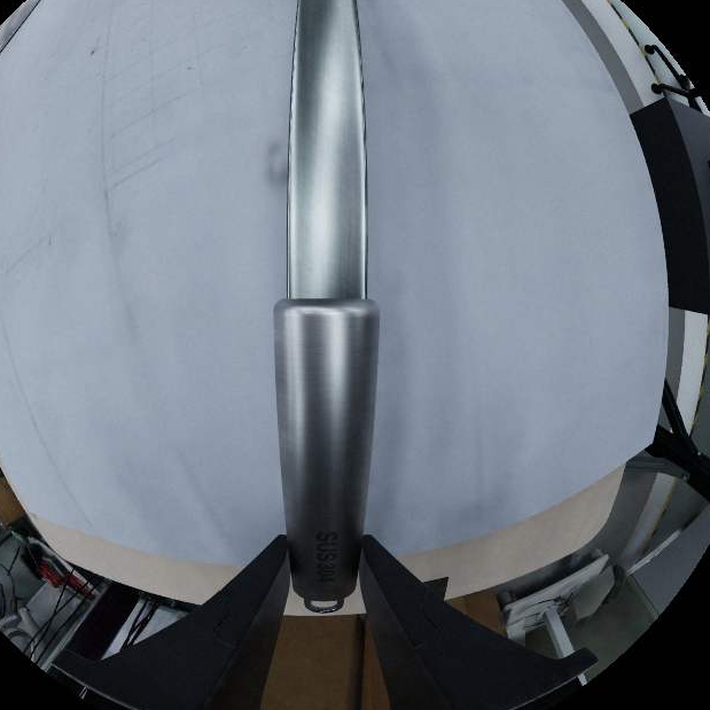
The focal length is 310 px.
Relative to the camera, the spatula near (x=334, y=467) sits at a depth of 2.5 inches.
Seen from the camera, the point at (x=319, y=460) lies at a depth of 2.5 inches.
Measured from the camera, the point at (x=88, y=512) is 5.2 inches away.
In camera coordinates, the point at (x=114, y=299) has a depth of 3.7 inches.
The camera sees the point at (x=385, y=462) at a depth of 4.4 inches.
